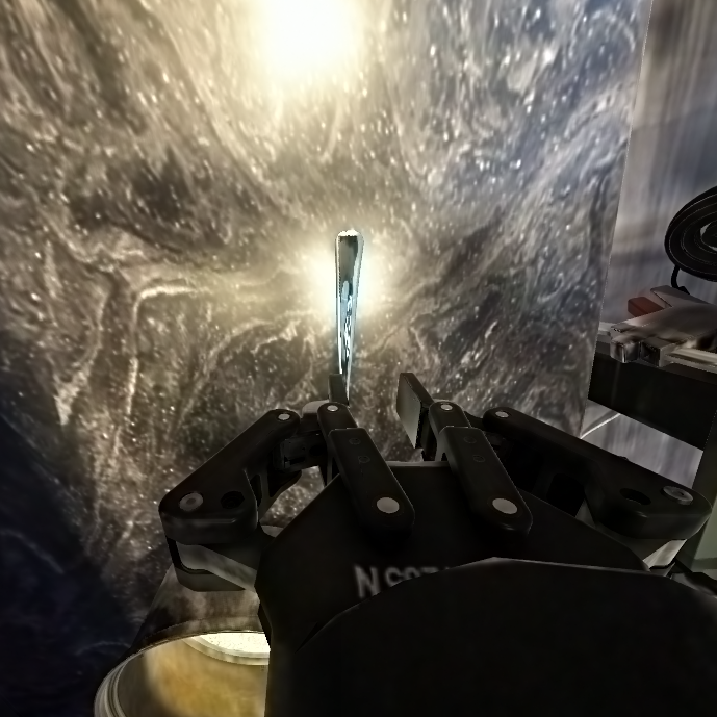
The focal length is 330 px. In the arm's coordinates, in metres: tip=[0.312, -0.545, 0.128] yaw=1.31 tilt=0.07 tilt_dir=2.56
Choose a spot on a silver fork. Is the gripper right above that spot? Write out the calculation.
Silver fork: pixel (355, 245)
Going straight down, the gripper lands at: (354, 362)
Error right in the image ~ -0.002 m
Error up in the image ~ 0.070 m
Image right, in the arm's axes = (cos(yaw), sin(yaw)) = (cos(1.31), sin(1.31)) = (0.258, 0.966)
Image up, in the arm's axes = (-sin(yaw), cos(yaw)) = (-0.966, 0.258)
Move = error right * image right + error up * image up = -0.002 * (0.258, 0.966) + 0.070 * (-0.966, 0.258) = (-0.068, 0.016) m
New position = tip + move = (0.312, -0.545) + (-0.068, 0.016) = (0.244, -0.529) m
Distance to move = sqrt((-0.068)**2 + 0.016**2) = 0.070 m
Lined up (within 0.02 m)? 0.070 >= 0.02, so no
